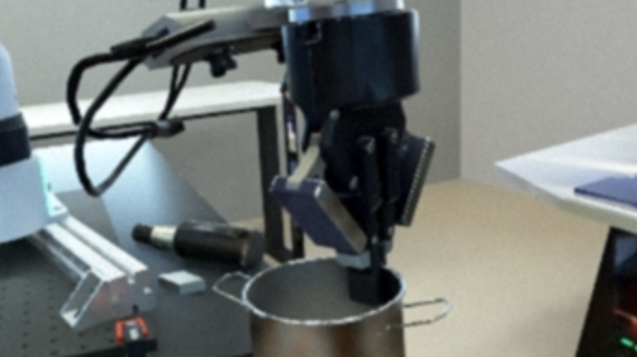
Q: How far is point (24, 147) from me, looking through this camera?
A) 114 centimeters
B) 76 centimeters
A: B
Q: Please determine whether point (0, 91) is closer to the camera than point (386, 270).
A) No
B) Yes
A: A
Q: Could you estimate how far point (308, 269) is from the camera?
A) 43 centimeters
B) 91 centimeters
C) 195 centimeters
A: A
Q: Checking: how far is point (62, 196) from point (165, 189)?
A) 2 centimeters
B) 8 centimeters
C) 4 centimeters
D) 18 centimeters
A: D
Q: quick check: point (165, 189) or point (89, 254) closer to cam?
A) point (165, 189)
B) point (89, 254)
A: B
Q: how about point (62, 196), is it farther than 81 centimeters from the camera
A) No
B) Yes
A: B
